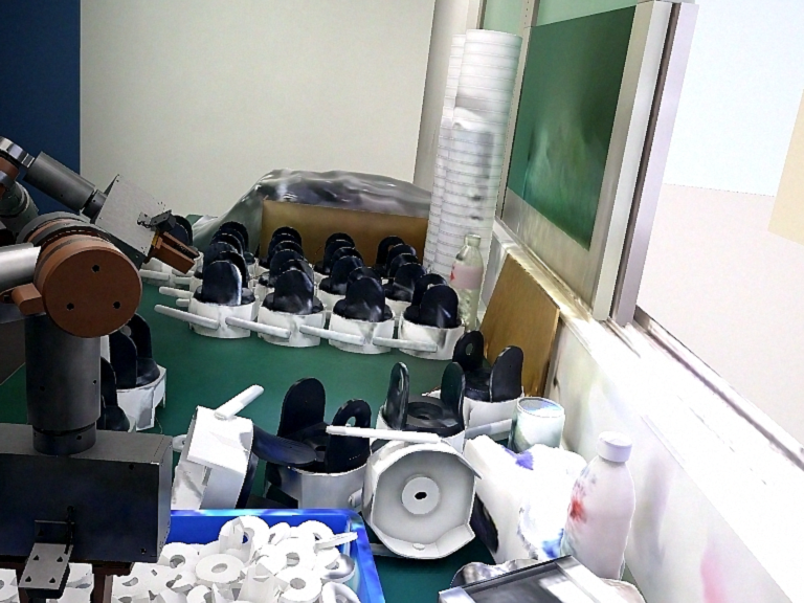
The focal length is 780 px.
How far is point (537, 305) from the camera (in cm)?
125.2
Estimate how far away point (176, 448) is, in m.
0.992
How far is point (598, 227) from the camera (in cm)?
112.5
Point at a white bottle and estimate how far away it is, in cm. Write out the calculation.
Location: (594, 515)
Edge pixels: (570, 496), (634, 510)
Apparent span = √((634 - 570)² + (510 - 496)²) = 66 px
Real span ≈ 5.8 cm
Depth = focal length × real span / apparent span = 780 × 5.8 / 66 = 68.5 cm
